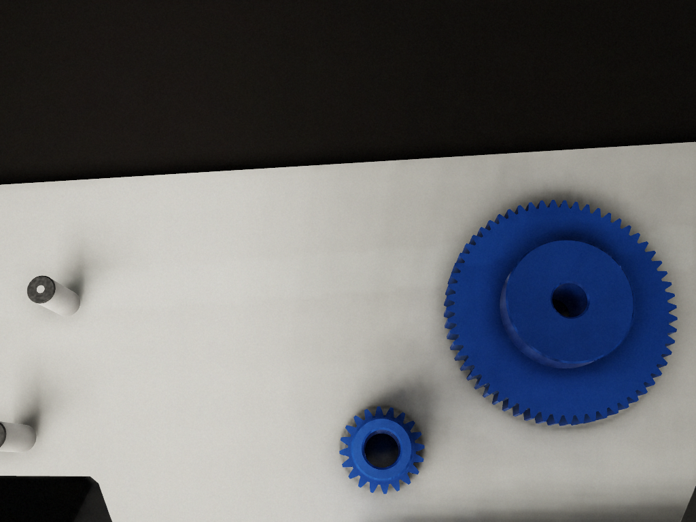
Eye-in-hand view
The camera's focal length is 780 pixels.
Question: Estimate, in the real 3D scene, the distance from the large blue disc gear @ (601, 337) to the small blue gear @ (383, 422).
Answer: 6.0 centimeters

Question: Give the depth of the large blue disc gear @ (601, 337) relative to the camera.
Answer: 20.0 centimeters

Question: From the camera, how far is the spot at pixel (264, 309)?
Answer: 22.6 centimeters

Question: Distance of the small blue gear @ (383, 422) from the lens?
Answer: 19.6 centimeters

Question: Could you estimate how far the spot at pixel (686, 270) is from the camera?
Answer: 22.4 centimeters

